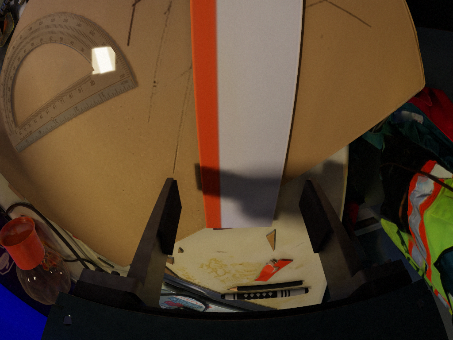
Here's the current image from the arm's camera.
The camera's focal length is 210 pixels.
For the fingertips to be even with the clear protractor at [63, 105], the arm must advance 2cm.
The distance between the lens and the metal ruler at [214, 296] is 30cm.
From the fingertips, the distance to the white strip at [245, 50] comes to 9cm.
Laterally, the black pencil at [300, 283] lies away from the gripper tips by 10cm right.
The sideways correction needed to align the end effector with the metal ruler is 3cm left.
Counting only the direction the gripper points, the black pencil is ahead of the jaw tips by 2cm.
The arm's lateral step to align the jaws with the clear protractor is 12cm left.
Depth-wise, along the approach, pixel [346, 46] lies in front of the fingers by 2cm.
